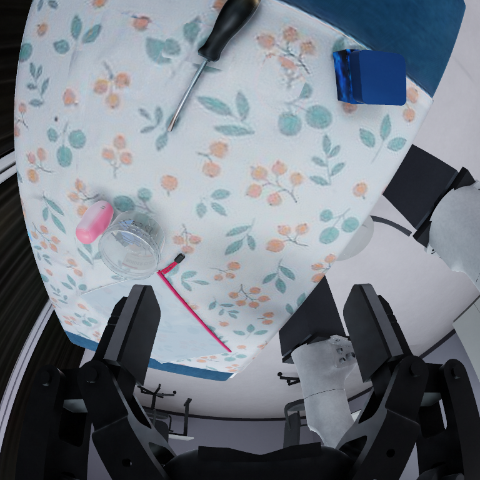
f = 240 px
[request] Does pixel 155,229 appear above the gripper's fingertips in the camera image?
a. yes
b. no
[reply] a. yes
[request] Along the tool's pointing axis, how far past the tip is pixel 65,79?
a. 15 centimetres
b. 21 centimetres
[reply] b. 21 centimetres
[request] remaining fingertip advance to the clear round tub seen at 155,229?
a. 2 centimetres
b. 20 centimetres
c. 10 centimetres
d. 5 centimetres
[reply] b. 20 centimetres
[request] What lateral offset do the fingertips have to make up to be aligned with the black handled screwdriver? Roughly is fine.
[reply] Left: 2 centimetres
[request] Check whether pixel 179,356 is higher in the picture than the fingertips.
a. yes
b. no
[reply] b. no
